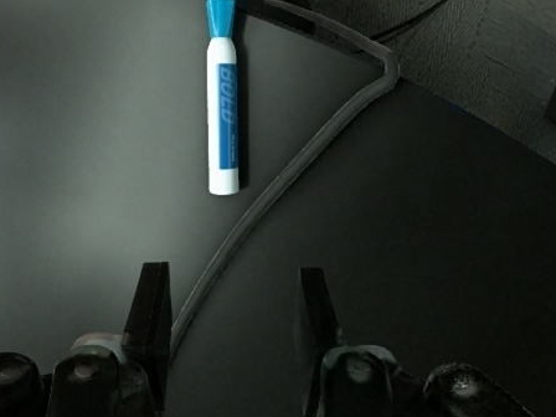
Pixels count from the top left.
planar end effector move to pixel x=137, y=25 ... 6 centimetres left and 7 centimetres up
fingertip distance (the marker located at x=224, y=138) ... 15 centimetres
pixel x=137, y=25 distance along gripper axis ... 19 centimetres
